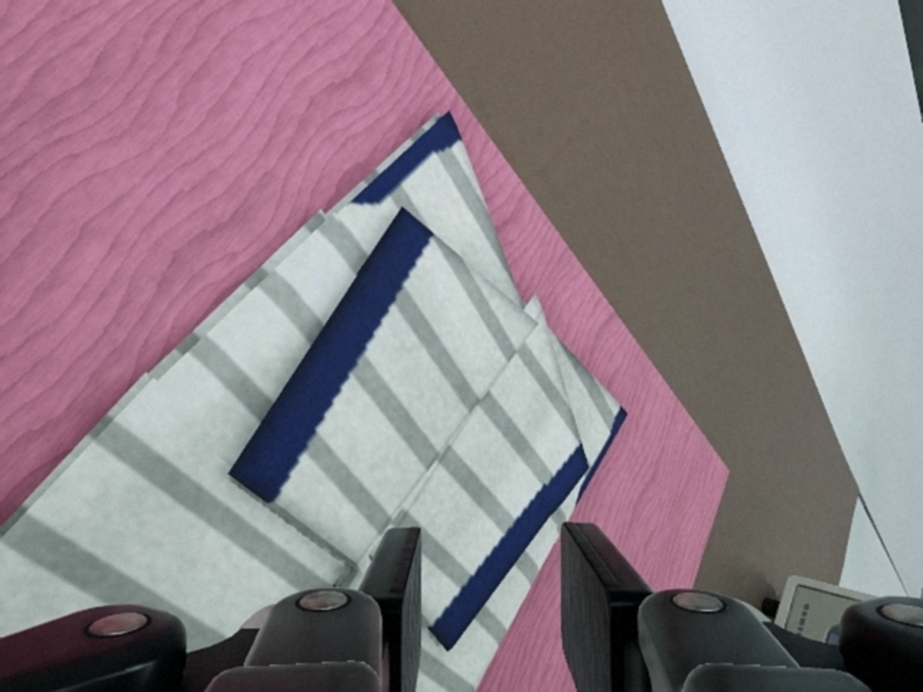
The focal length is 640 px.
**How much distance separates the camera from the surface at (570, 3) in m? A rough figure will do.**
Roughly 0.43 m from the viewpoint.

**How much distance separates the camera from the surface at (330, 147) in m? A rough figure will do.**
Roughly 0.20 m from the viewpoint.

**How much distance separates the camera from the surface at (655, 475) in m? A rough figure will do.**
Roughly 0.33 m from the viewpoint.

**Tell me the horizontal and vertical moves to align the end effector with the surface at (570, 3). In m, please. A rough figure will do.**
The move is 0.07 m to the right and 0.28 m up.

**Give me the in-plane correction for aiming the gripper at the surface at (330, 147). In m, please. A rough figure will do.**
0.05 m to the left and 0.11 m up to line up with the surface at (330, 147).

**Are you pointing at the surface at (655, 475) closely enough that the miss is under 0.04 m? (yes/no)**
no

